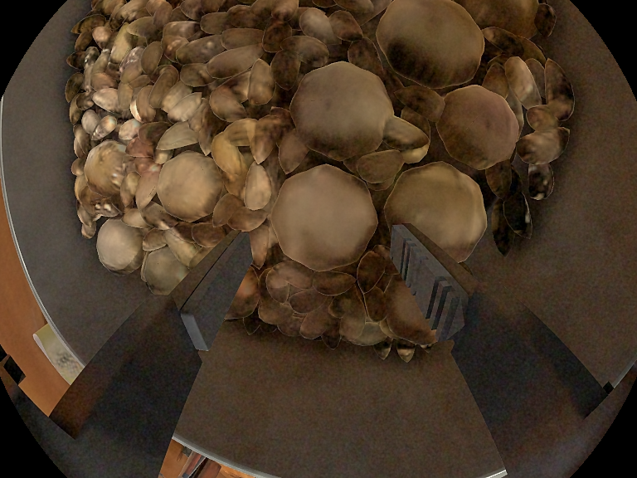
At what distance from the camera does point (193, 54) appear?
The camera is 0.079 m from point (193, 54).
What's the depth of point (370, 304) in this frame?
It's roughly 0.119 m from the lens.
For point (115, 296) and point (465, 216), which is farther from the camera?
Looks like point (115, 296).
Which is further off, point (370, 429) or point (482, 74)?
point (370, 429)
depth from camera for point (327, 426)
Somewhere near 0.097 m.
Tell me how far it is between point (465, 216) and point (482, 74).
Around 0.069 m.
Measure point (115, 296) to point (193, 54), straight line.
Close to 0.181 m.
